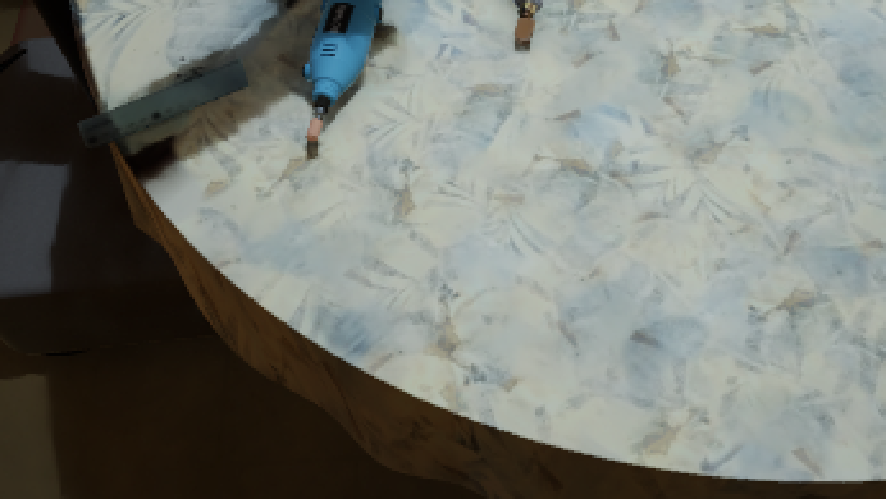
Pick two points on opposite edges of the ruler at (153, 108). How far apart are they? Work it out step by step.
Real size ~ 13.7 cm
Opposite edges: (82, 137), (245, 72)
Apparent size = sqrt((245 - 82)**2 + (137 - 72)**2) = 175 px
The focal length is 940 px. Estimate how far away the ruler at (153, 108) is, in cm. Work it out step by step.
Depth = focal length * real size / apparent size = 940 * 13.7 / 175 = 73.6 cm
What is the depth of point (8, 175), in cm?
136.9
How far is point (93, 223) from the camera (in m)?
1.32
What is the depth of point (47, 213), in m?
1.33
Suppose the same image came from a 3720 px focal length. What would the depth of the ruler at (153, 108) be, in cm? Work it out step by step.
Depth = focal length * real size / apparent size = 3720 * 13.7 / 175 = 291.2 cm
